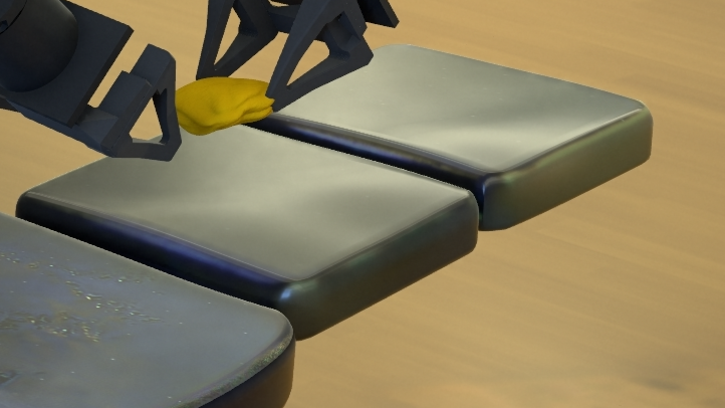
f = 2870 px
Tell me the distance from the viewpoint to the surface at [405, 132]. In m, please. Just the number.
=> 2.01
Tell me the distance from the viewpoint to the yellow cloth at pixel [242, 98]. In m, please. Just the number.
=> 1.75
Tell me the distance from the viewpoint to the surface at [228, 314]. In m, please. Just the number.
=> 1.71
Tell me the distance from the viewpoint to the surface at [539, 82]. In m, please. Just the number.
=> 2.12
Tell me the distance from the viewpoint to the surface at [25, 371]. In m, please. Just the number.
=> 1.59
